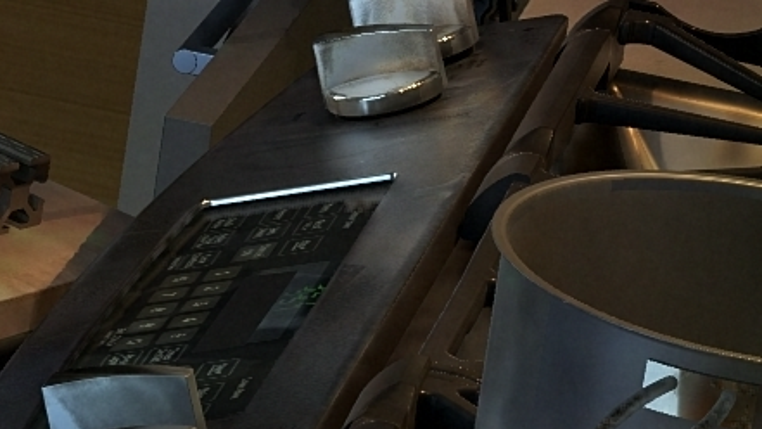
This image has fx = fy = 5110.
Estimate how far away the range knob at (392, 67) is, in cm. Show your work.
Physical span ≈ 5.3 cm
Opposite edges: (319, 82), (442, 57)
Span in pixels = sqrt((442 - 319)^2 + (82 - 57)^2) = 126 px
Distance = focal length * physical span / span in pixels = 5110 * 5.3 / 126 = 214.9 cm
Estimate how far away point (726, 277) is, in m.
1.701
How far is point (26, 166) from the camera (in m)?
2.458
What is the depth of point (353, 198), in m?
2.040
